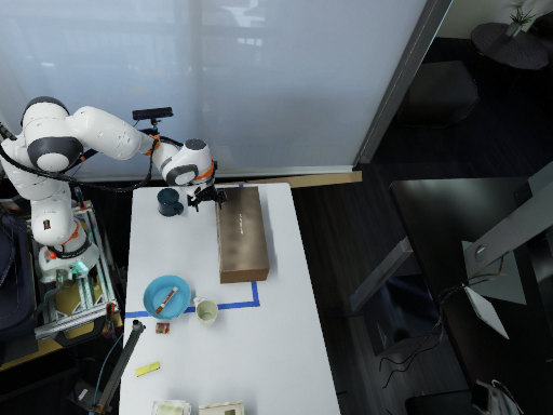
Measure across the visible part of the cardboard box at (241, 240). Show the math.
Actual span ≈ 42.9 cm
Edges: (238, 187), (245, 282)
Apparent span = √((245 - 238)² + (282 - 187)²) = 95 px
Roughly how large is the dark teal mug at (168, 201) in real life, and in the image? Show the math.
Actual span ≈ 12.9 cm
Edges: (166, 188), (172, 216)
Apparent span = √((172 - 166)² + (216 - 188)²) = 29 px
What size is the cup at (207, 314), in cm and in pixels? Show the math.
Actual span ≈ 9.8 cm
Edges: (204, 298), (209, 325)
Apparent span = √((209 - 204)² + (325 - 298)²) = 27 px
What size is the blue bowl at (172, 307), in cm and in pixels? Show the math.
Actual span ≈ 16.9 cm
Edges: (151, 282), (182, 312)
Apparent span = √((182 - 151)² + (312 - 282)²) = 43 px
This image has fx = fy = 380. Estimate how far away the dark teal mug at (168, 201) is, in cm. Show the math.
Distance = focal length × actual span / apparent span = 380 × 12.9 / 29 = 169.0 cm
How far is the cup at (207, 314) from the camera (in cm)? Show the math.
Distance = focal length × actual span / apparent span = 380 × 9.8 / 27 = 137.9 cm
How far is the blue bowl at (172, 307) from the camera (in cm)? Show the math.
Distance = focal length × actual span / apparent span = 380 × 16.9 / 43 = 149.3 cm
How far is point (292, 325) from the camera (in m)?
1.51
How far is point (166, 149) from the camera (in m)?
1.27
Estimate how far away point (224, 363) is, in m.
1.39
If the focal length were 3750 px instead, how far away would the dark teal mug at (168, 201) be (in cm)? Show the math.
Distance = focal length × actual span / apparent span = 3750 × 12.9 / 29 = 1668.1 cm
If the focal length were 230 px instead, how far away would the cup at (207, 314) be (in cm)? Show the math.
Distance = focal length × actual span / apparent span = 230 × 9.8 / 27 = 83.5 cm
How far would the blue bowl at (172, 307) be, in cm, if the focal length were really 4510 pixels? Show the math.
Distance = focal length × actual span / apparent span = 4510 × 16.9 / 43 = 1772.5 cm
